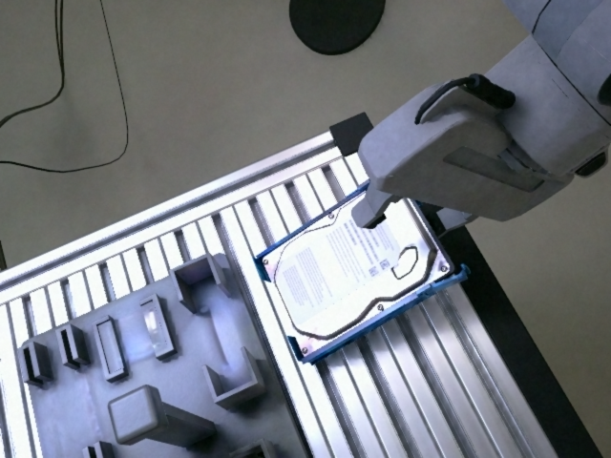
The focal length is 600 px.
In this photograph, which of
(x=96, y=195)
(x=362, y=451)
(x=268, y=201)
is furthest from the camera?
(x=96, y=195)

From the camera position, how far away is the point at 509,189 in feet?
1.508

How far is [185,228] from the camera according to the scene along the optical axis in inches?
23.59

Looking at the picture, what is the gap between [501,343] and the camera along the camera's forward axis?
0.510 meters

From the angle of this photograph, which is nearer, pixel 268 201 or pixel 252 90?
pixel 268 201

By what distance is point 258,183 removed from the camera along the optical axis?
0.608 meters

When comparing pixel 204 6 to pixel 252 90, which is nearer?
pixel 252 90

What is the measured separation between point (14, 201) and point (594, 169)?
5.093 ft

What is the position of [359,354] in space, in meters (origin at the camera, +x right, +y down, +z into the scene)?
(0.047, 0.109, 0.521)

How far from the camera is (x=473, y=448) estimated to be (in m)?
0.478

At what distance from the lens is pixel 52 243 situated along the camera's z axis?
156.1 centimetres

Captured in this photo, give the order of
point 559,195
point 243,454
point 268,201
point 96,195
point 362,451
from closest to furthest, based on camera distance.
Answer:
point 243,454 → point 362,451 → point 268,201 → point 559,195 → point 96,195

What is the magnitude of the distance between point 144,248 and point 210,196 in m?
0.085

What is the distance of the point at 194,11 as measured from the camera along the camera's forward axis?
1833 mm

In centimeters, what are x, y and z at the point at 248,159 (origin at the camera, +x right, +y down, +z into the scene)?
(-14.9, -18.1, 158.0)

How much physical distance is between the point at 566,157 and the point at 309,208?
0.261 meters

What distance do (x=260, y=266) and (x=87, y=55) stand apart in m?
1.523

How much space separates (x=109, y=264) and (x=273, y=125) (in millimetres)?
1071

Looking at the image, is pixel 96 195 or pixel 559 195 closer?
pixel 559 195

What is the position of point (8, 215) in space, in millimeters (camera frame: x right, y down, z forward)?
(-799, -37, 1619)

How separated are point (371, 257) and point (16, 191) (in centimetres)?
143.1

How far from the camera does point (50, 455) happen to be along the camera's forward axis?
516 mm

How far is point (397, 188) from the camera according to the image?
0.386 meters
